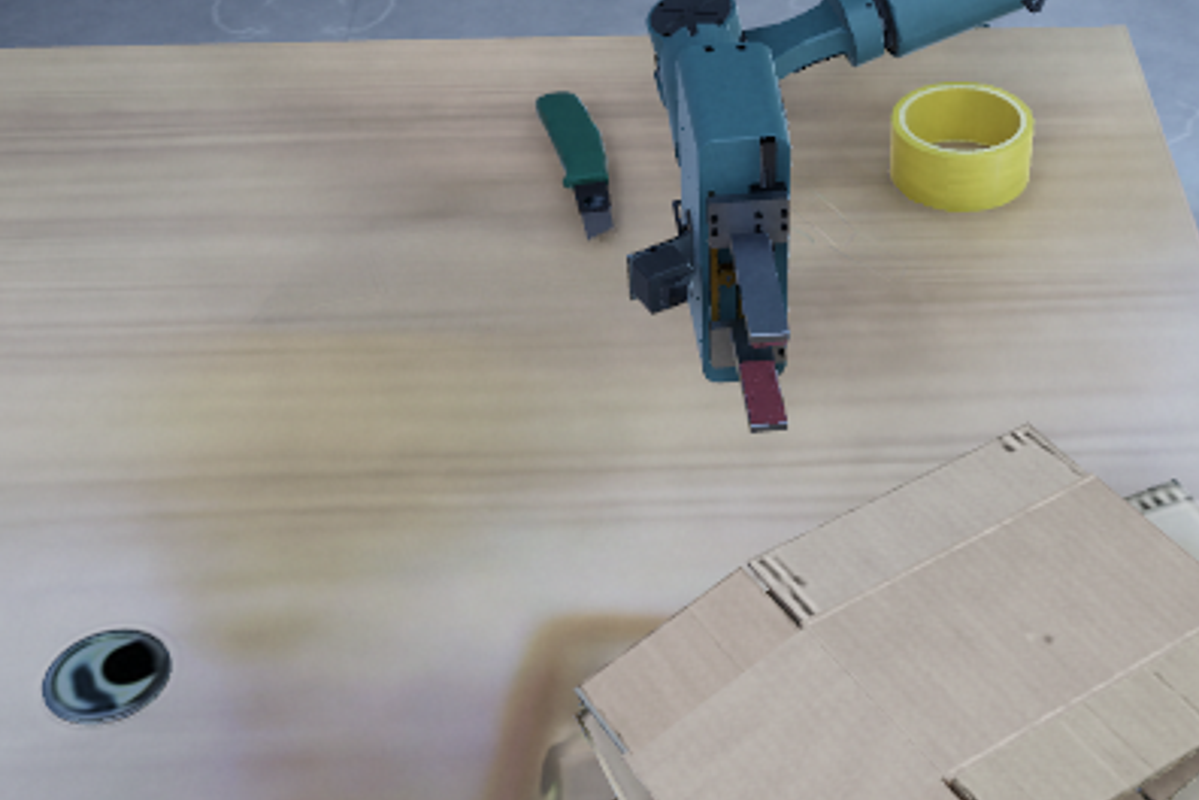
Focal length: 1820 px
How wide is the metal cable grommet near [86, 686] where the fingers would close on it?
5.9 centimeters.
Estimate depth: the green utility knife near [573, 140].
118.8 centimeters.
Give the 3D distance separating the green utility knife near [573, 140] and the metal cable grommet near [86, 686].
49.1 centimeters.
